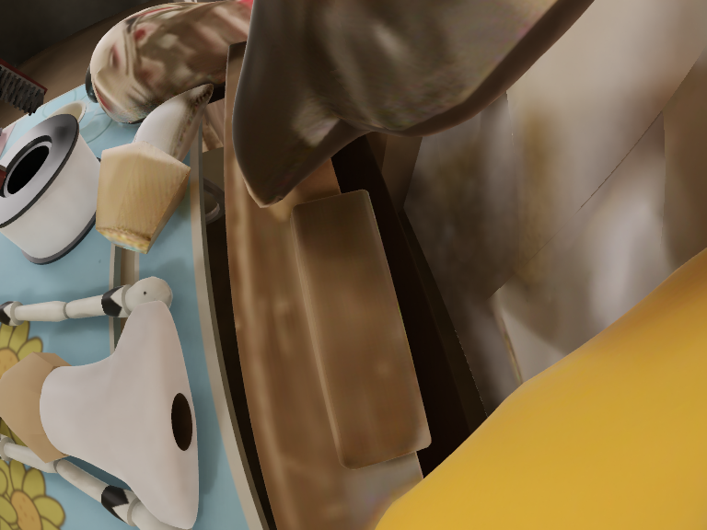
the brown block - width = 0.023 metres
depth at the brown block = 0.093 metres
